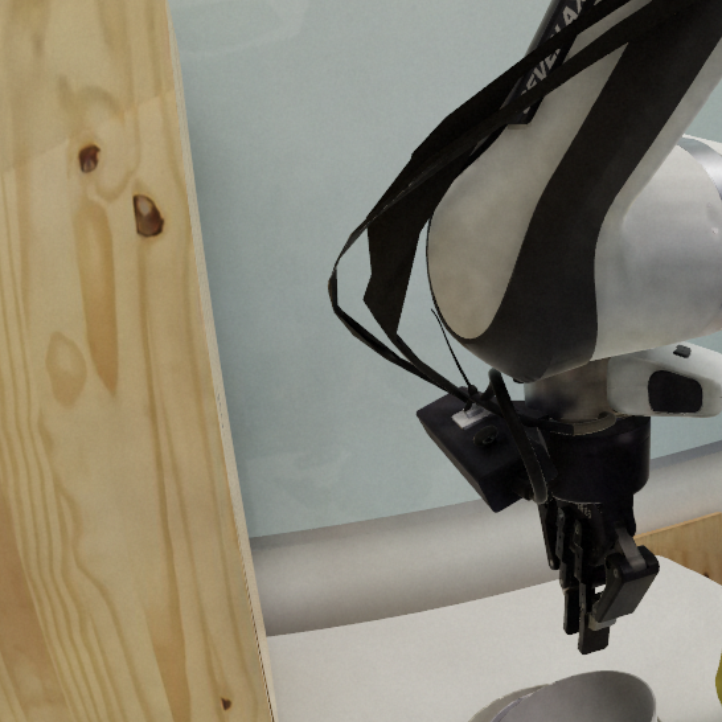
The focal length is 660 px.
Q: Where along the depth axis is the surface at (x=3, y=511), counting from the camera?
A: Roughly 49.1 cm.
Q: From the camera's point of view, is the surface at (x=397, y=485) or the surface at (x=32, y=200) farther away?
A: The surface at (x=397, y=485).
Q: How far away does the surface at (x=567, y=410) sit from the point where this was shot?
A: Roughly 36.0 cm.
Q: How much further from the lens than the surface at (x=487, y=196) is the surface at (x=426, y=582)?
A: Roughly 78.0 cm.
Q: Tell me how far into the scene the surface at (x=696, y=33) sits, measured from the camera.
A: Roughly 14.3 cm.
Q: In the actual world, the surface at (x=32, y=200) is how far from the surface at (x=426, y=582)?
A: Roughly 81.8 cm.
